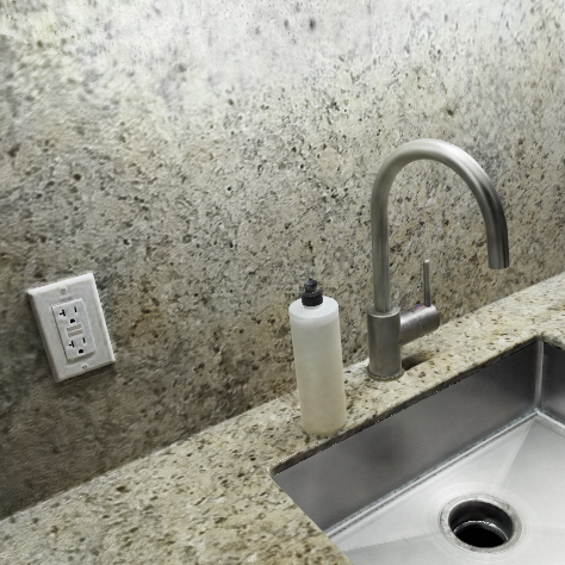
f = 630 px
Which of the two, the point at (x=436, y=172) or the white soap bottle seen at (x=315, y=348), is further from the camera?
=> The point at (x=436, y=172) is the farther one.
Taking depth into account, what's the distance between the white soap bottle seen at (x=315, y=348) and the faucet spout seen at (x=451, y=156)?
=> It's about 27.3 centimeters.
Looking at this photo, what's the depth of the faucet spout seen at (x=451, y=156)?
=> It's roughly 69.4 centimeters from the lens.
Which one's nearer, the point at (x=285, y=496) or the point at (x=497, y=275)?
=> The point at (x=285, y=496) is in front.
